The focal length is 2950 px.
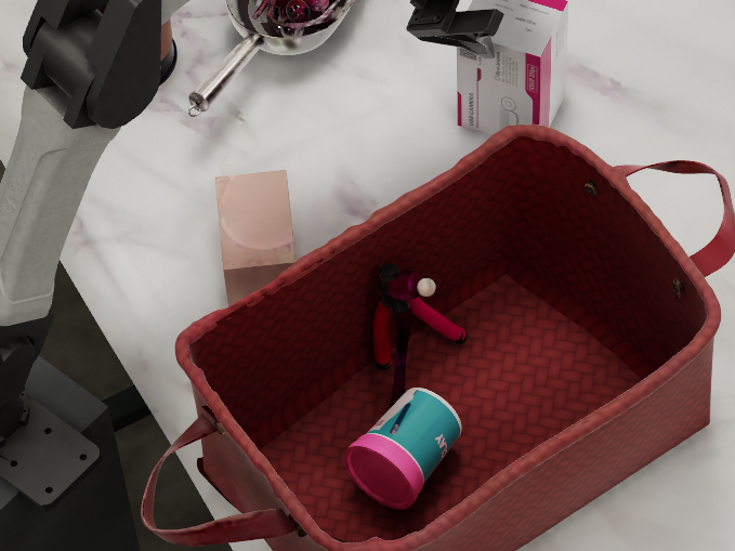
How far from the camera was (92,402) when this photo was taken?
95.95 inches

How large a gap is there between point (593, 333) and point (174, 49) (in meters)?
0.481

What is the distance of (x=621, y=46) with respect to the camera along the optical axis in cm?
262.7

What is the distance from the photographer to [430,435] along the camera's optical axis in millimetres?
2334

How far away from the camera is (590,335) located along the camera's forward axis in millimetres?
2443

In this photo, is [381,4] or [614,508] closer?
[614,508]

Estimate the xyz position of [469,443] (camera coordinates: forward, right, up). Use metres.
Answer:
(2.391, 0.082, -0.136)

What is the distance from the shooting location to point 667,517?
234.6 centimetres

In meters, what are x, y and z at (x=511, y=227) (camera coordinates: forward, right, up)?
(2.441, 0.119, 0.039)

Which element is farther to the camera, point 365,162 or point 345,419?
point 365,162

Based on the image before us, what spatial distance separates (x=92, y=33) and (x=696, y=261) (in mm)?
500

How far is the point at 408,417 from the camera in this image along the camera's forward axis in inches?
92.01

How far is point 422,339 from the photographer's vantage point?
8.043 feet

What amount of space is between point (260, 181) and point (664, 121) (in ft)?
1.195

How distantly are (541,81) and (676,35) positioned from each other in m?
0.193

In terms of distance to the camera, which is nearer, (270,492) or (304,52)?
(270,492)

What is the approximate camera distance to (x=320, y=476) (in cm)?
238.0
